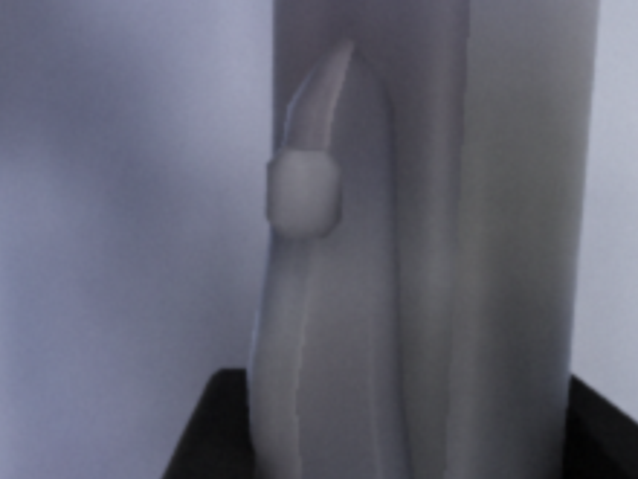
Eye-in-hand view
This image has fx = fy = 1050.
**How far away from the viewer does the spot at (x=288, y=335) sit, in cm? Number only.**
7.3

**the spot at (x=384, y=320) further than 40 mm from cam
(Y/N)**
Y

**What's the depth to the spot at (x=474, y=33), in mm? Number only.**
71

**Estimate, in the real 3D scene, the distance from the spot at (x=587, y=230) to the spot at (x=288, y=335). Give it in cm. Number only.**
9.0

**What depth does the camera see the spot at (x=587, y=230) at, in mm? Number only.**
154

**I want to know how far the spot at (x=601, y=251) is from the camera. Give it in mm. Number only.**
154

